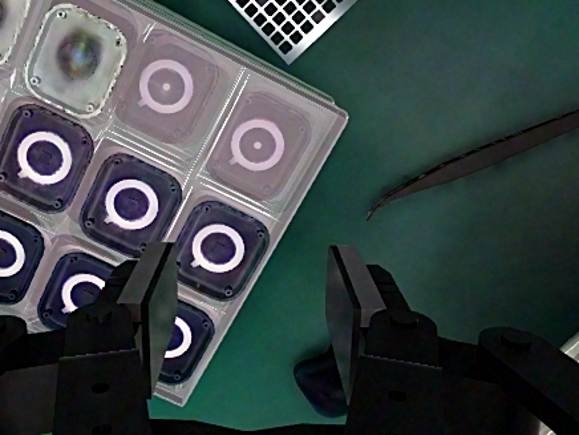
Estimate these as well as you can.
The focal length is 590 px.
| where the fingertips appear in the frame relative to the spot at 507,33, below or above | below |
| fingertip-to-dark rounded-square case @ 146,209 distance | 11.9 cm |
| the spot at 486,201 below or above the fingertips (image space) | above |
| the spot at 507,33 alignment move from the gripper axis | 11.7 cm to the right, then 5.8 cm up |
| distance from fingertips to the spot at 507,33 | 19.8 cm |
